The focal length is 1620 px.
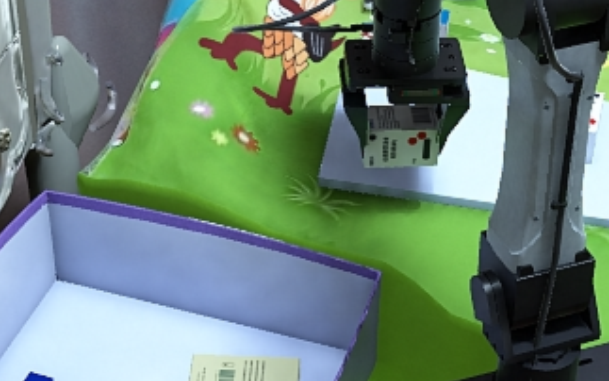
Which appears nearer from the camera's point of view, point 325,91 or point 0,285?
point 0,285

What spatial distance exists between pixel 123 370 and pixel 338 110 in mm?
332

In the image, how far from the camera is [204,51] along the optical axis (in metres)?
1.59

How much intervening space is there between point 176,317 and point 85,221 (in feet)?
0.41

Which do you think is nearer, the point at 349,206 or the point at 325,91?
the point at 349,206

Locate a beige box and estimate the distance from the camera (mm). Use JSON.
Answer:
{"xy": [229, 380], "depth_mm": 1409}

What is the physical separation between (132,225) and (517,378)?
43.1 centimetres

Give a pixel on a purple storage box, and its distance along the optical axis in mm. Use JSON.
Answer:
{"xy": [131, 297], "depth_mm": 1564}

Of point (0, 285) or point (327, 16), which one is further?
point (327, 16)

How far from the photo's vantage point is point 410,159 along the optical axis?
1448mm

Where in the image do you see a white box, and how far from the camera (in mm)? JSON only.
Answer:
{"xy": [411, 127], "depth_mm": 1431}

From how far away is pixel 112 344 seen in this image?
4.972ft

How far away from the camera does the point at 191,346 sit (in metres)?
1.51

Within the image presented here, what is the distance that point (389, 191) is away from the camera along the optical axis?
150.5cm

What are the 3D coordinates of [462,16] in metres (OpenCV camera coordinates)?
(0.173, -0.190, 1.753)

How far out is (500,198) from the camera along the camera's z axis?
3.949 feet

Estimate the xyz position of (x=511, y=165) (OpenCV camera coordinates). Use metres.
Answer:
(0.151, -0.018, 1.174)

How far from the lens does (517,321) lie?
4.003 ft

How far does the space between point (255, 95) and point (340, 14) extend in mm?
195

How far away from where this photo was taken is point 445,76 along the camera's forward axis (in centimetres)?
137.9
